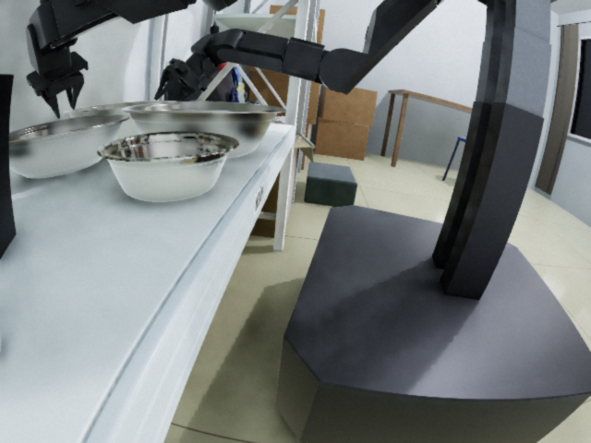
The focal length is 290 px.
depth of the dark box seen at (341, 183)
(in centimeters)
139.9 cm
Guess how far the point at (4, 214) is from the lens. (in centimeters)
12.2 cm
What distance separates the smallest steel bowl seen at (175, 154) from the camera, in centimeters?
29.8 cm
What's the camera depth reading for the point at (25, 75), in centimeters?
32.5 cm
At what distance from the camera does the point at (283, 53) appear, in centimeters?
53.6 cm
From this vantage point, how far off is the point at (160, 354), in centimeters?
9.8 cm
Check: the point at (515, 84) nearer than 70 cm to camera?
yep
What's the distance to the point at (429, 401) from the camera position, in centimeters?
27.7 cm
